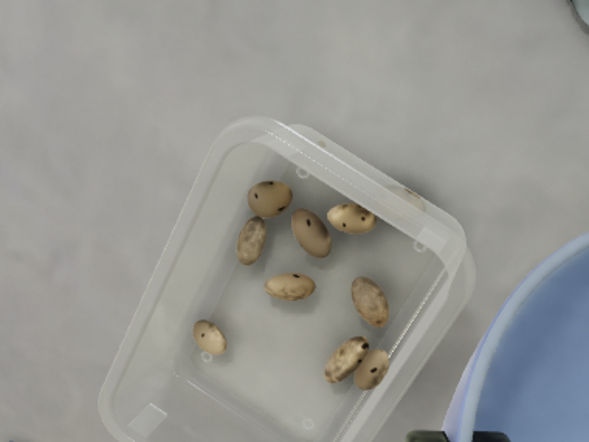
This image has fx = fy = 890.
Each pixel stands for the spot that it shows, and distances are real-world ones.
Distance of pixel (x=110, y=196) relative to pixel (x=360, y=211)? Round it. Spell it out.

Twelve centimetres.

what is distance of pixel (x=360, y=211) to the camera
Round it. Spell it out.

Thirty-four centimetres.

What's the 3D distance pixel (x=110, y=34) to pixel (x=44, y=340)? Round it. Spell it out.

Fifteen centimetres.

Find the depth of pixel (x=110, y=196). Round it. Spell it out.

Forty centimetres.

Quick one: depth of pixel (x=110, y=34)? Round it. Spell it out.

Thirty-seven centimetres.

